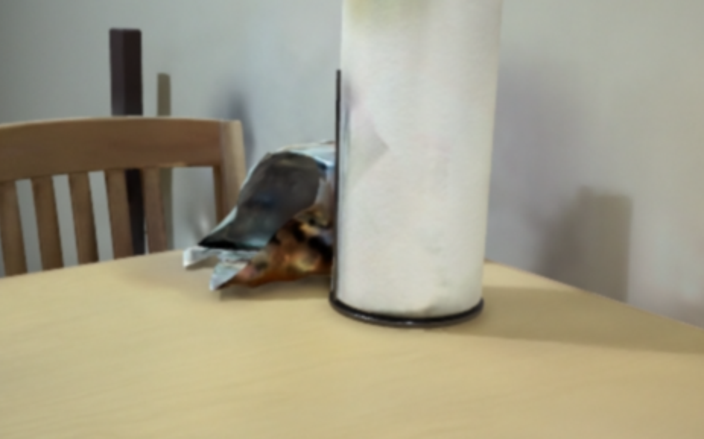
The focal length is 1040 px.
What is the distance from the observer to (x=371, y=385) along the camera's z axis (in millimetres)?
778

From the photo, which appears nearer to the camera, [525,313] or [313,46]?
[525,313]

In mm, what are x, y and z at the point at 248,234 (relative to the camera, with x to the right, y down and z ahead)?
(-114, 17, 1153)

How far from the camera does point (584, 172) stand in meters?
1.13

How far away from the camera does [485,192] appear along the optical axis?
0.91m

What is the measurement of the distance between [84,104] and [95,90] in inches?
2.50

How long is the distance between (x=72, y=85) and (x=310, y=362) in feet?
5.03

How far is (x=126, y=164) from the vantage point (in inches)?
51.56

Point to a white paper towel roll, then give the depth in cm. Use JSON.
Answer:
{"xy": [391, 227], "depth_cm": 88.0}

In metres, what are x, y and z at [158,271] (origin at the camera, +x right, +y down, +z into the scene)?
(-0.192, 0.051, 1.043)

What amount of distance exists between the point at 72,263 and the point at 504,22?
1.40m

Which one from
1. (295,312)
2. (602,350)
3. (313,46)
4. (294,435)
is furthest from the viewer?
(313,46)

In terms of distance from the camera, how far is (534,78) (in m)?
1.17

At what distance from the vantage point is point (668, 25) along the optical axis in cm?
102.5

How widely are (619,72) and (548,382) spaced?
41.9 centimetres

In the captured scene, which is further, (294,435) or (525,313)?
(525,313)

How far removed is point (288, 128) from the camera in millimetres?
1578

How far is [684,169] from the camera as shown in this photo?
1.03 meters

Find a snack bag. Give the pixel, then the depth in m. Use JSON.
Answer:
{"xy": [263, 227], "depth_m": 1.169}
